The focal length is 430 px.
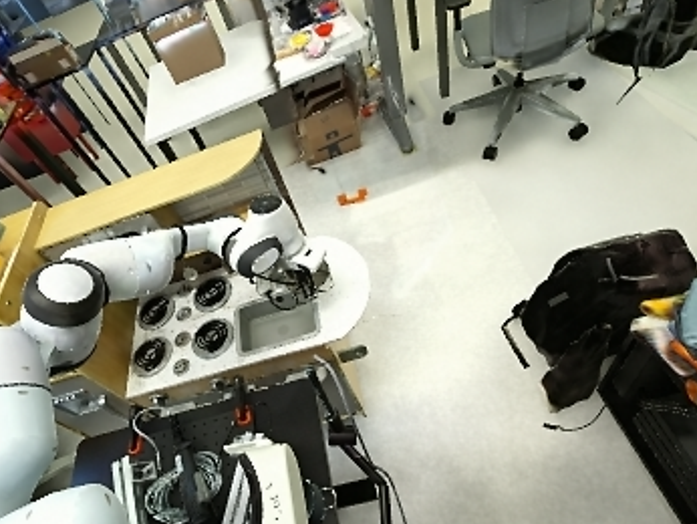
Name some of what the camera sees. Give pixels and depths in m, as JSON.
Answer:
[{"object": "white vr headset", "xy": [272, 490], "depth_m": 0.641}, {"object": "grey cable", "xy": [174, 514], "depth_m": 0.757}]

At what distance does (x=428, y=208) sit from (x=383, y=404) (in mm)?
987

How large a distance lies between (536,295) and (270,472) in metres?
1.18

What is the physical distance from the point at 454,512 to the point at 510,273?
3.063ft

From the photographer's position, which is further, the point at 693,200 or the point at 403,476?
the point at 693,200

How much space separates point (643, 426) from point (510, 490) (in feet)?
1.34

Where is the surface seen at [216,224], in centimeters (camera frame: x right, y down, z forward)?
(-29.6, -7.7, 91.9)

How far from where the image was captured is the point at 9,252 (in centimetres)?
96.0

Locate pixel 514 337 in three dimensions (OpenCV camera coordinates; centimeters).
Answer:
(58.8, 28.8, 165.1)

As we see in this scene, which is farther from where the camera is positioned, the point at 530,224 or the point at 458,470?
the point at 530,224

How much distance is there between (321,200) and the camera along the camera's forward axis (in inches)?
92.70

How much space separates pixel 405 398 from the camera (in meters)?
1.58

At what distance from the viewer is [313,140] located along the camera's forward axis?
2.43 meters

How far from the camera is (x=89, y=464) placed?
35.15 inches

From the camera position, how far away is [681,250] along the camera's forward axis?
1.32m

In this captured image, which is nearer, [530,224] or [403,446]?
[403,446]

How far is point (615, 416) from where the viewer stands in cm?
139.7

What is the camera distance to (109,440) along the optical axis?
922mm
